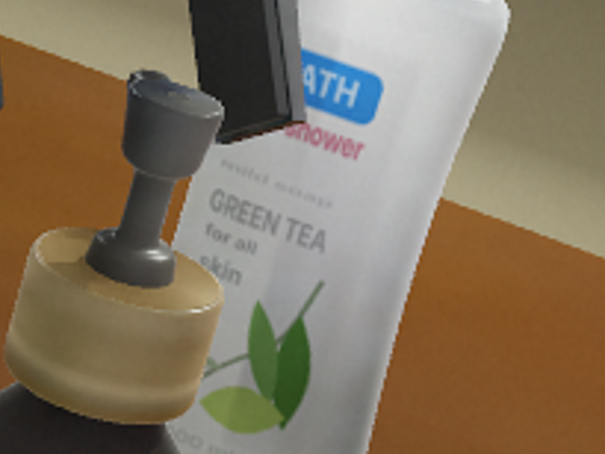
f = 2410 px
Q: How far does the camera sit from pixel column 101, row 263, in cm? Roughly is fine. Answer in JSON.
A: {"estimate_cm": 45}
Q: How far away from the viewer does pixel column 234, row 45 sit, in cm? Roughly is fine. Answer in JSON.
A: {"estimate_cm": 48}
Q: does pixel column 131, row 98 exceed 70 cm in distance from the camera
Answer in JSON.
A: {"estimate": false}
